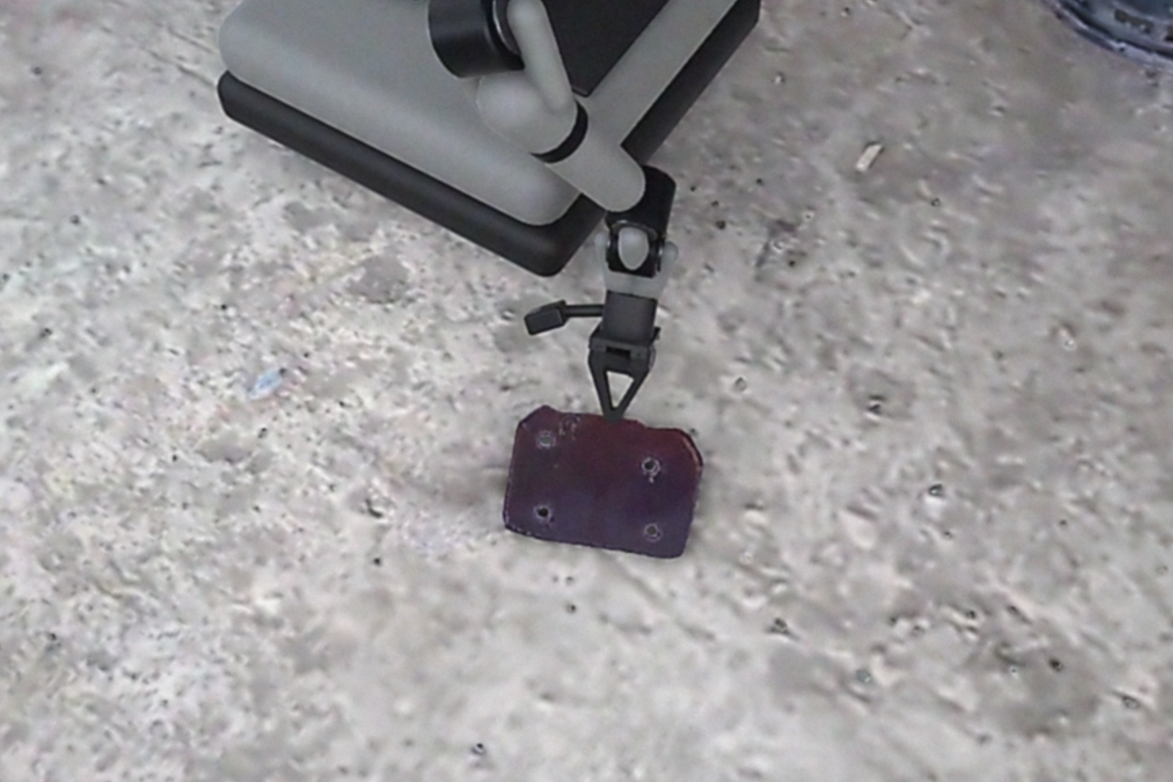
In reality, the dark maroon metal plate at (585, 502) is 0.5 feet wide.
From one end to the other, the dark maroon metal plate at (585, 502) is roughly 0.7 feet.
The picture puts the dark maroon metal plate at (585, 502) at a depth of 5.5 feet.
